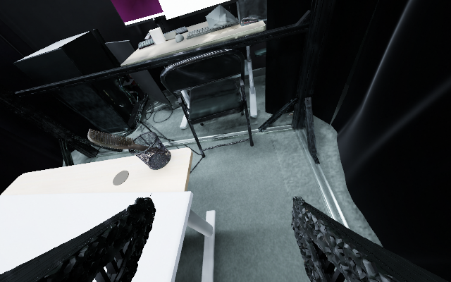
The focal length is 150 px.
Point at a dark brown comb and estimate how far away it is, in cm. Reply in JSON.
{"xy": [115, 144], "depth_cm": 41.4}
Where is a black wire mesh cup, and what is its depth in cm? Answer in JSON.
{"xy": [154, 161], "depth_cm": 47.2}
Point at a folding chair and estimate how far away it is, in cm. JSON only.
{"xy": [211, 73], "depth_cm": 79.4}
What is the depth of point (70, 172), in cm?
59.4
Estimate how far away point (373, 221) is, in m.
0.665
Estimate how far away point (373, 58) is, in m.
0.702
